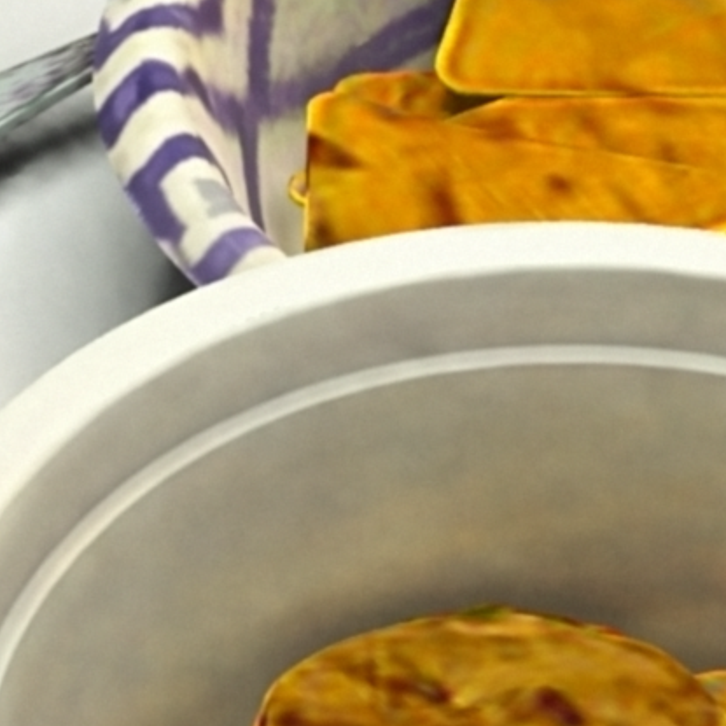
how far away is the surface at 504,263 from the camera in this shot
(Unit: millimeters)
Seen from the camera, the surface at 504,263 lies at a depth of 367 mm.
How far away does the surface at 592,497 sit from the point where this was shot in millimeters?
Along the camera's viewing axis, the surface at 592,497 is 378 mm out.
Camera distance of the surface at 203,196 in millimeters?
Relative to the camera, the surface at 203,196 sits at a depth of 408 mm.
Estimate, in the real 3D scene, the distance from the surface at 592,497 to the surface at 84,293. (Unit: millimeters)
Taking depth into account, the surface at 592,497 and the surface at 84,293 are 100 mm apart.
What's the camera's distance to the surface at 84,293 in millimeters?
The z-distance from the camera to the surface at 84,293 is 452 mm.
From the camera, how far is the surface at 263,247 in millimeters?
In this image, the depth of the surface at 263,247 is roughly 401 mm.
